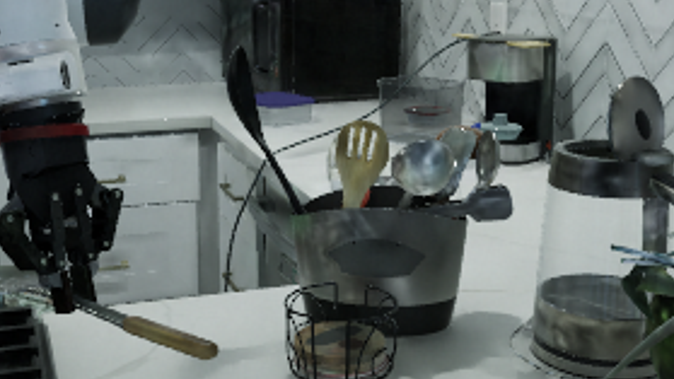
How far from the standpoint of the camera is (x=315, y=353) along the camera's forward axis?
3.392 ft

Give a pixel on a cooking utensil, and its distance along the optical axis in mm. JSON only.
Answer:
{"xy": [148, 331], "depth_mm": 802}

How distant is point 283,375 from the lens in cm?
108.1

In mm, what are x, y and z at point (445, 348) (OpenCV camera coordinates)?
(125, 183, 1154)

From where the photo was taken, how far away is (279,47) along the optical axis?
108.65 inches

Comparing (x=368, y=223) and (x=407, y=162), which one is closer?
(x=407, y=162)

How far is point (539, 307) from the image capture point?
1.121 meters

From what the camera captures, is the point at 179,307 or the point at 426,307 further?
the point at 179,307

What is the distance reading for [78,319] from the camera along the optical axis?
123.0 cm

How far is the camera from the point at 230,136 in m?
2.422

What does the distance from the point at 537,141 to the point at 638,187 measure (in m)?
1.064

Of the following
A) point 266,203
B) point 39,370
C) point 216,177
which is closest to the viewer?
point 39,370

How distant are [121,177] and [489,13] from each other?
40.97 inches

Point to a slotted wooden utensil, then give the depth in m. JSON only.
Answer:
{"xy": [361, 170], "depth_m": 1.104}

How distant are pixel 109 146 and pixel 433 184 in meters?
1.680

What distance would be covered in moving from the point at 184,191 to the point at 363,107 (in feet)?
1.813

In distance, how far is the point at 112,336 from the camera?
118.0cm

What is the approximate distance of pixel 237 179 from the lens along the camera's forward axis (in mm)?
2394

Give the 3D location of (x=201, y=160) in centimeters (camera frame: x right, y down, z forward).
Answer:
(-37.0, -7.9, 269.5)
